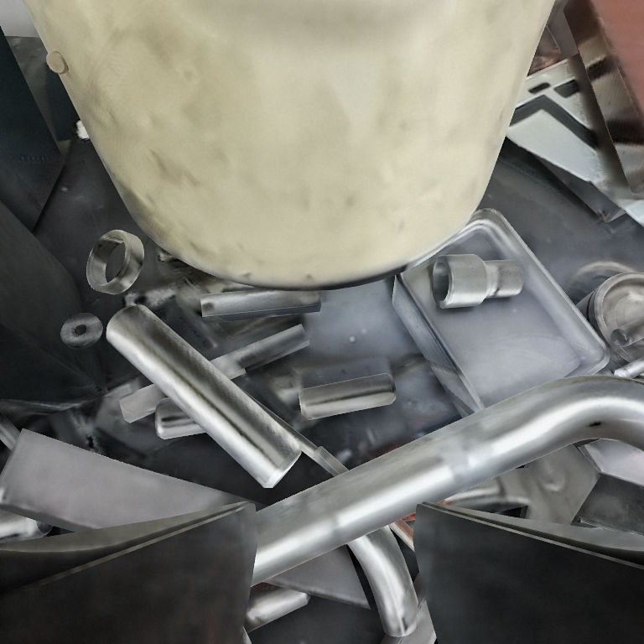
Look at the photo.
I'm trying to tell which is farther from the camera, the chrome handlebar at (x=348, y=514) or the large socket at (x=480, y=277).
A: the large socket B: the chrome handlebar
A
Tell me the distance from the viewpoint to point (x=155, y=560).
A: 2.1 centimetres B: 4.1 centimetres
B
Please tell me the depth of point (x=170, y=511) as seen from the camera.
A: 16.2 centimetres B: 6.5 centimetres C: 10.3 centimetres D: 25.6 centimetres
A
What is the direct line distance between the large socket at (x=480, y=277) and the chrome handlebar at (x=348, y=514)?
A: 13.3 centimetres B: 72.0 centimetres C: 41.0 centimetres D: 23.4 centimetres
A
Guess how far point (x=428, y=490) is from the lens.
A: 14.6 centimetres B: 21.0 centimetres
A
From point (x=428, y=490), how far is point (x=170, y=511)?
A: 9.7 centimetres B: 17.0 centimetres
A
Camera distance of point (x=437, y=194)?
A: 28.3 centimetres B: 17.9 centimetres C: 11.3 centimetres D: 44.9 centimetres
B
